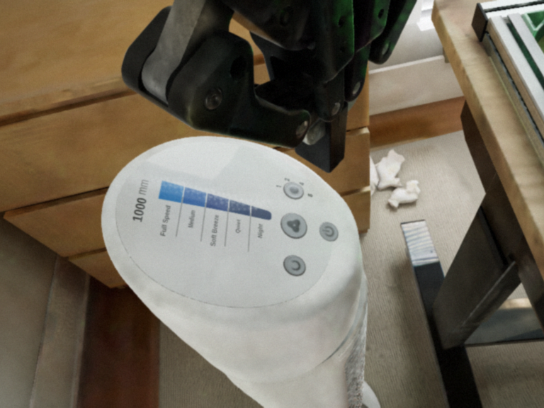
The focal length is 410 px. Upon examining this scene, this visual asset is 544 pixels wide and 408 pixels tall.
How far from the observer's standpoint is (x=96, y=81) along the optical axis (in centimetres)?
63.9

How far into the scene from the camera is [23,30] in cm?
74.9

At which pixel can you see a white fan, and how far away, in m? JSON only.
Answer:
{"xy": [224, 207], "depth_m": 0.221}

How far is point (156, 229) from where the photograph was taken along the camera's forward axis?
203 mm

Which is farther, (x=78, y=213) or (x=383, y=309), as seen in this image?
(x=383, y=309)

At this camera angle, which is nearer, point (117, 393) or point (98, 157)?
point (98, 157)

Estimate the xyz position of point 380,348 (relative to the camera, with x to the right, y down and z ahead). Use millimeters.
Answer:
(291, 386, 1087)

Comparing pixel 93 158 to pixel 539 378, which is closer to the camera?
pixel 93 158

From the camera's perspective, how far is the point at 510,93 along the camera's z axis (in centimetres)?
48.8

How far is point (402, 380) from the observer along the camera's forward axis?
3.404ft

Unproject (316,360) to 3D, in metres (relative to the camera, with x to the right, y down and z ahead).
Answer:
(0.028, 0.097, 0.252)

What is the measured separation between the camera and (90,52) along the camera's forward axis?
2.238 ft

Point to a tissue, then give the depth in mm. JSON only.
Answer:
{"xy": [391, 165], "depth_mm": 1344}

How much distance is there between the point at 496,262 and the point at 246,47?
55.7 centimetres

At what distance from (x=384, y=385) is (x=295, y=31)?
43.15 inches

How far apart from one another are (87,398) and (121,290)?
0.309 meters

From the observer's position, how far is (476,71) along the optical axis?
521 mm

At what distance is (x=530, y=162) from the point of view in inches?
17.23

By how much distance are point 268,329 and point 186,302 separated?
4.2 cm
